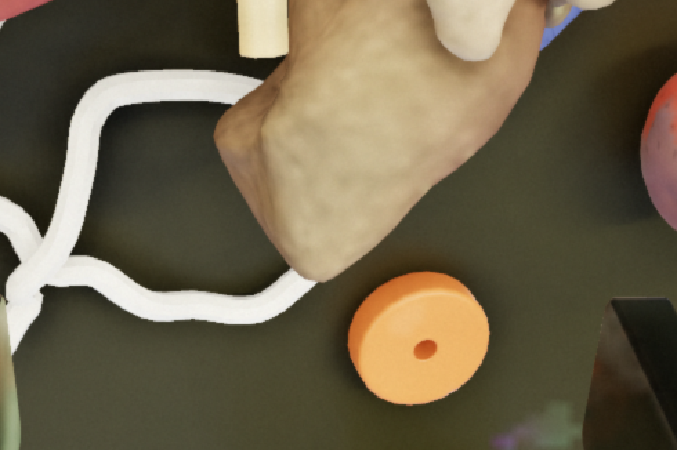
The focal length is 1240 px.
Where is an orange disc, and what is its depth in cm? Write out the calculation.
Location: (426, 354)
Edges: (359, 373), (477, 302)
Apparent size = sqrt((477 - 359)^2 + (373 - 302)^2) = 138 px
Real size: about 3.5 cm
Depth = focal length * real size / apparent size = 1240 * 3.5 / 138 = 31.4 cm
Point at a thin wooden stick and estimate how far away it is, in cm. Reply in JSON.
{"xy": [270, 7], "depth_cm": 18.4}
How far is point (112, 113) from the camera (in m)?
0.274
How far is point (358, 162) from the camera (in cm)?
21.6
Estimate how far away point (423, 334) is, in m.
0.312
